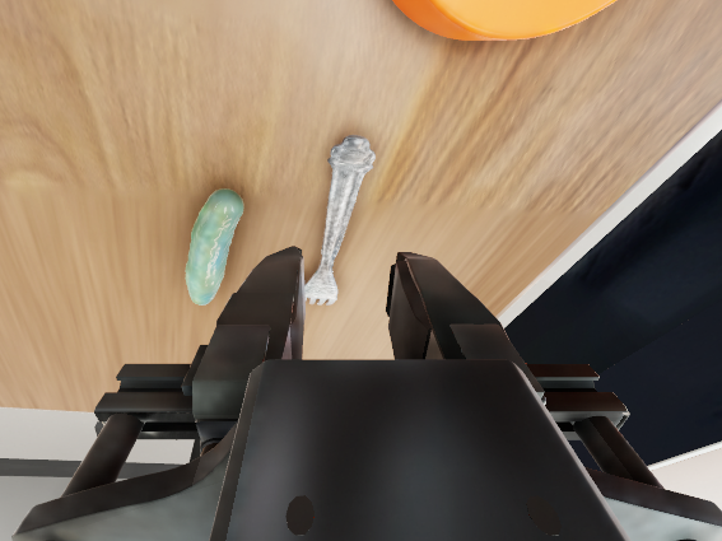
**Is the grey fork @ (345, 168) less than 10 centimetres from the gripper's fingertips? (Y/N)**
Y

**Let me know the depth of the green cucumber @ (203, 251). Round it. Spell it out.**
fourteen centimetres

**How far forward is the spot at pixel (411, 41), measured from the fingertips along where the gripper points? Round it. Spell it out.**
five centimetres

**Shift the hand to face the spot at pixel (411, 41): how much over and up or down? Round it. Spell it out.**
right by two centimetres, up by seven centimetres

